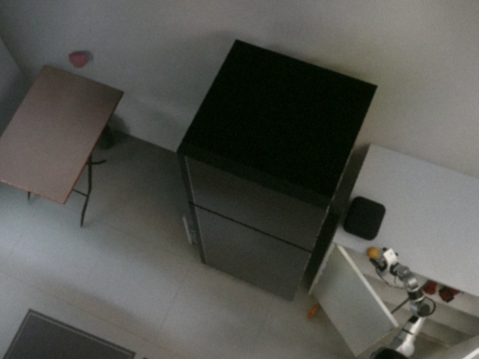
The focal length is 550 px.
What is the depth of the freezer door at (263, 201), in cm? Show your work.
Real size ≈ 65.3 cm
Edges: (180, 170), (321, 224)
Size in pixels = sqrt((321 - 180)^2 + (224 - 170)^2) = 151 px
Distance = focal length * real size / size in pixels = 550 * 65.3 / 151 = 237.8 cm
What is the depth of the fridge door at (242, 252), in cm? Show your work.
Real size ≈ 65.2 cm
Edges: (195, 233), (302, 276)
Size in pixels = sqrt((302 - 195)^2 + (276 - 233)^2) = 115 px
Distance = focal length * real size / size in pixels = 550 * 65.2 / 115 = 311.8 cm
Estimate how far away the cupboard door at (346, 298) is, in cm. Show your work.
Real size ≈ 46.4 cm
Edges: (324, 268), (377, 340)
Size in pixels = sqrt((377 - 324)^2 + (340 - 268)^2) = 89 px
Distance = focal length * real size / size in pixels = 550 * 46.4 / 89 = 286.7 cm
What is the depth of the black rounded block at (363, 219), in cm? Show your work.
Real size ≈ 18.7 cm
Edges: (357, 236), (371, 200)
Size in pixels = sqrt((371 - 357)^2 + (236 - 200)^2) = 39 px
Distance = focal length * real size / size in pixels = 550 * 18.7 / 39 = 263.7 cm
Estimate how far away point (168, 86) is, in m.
3.29
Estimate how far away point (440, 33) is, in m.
2.07
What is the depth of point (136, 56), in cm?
315.1
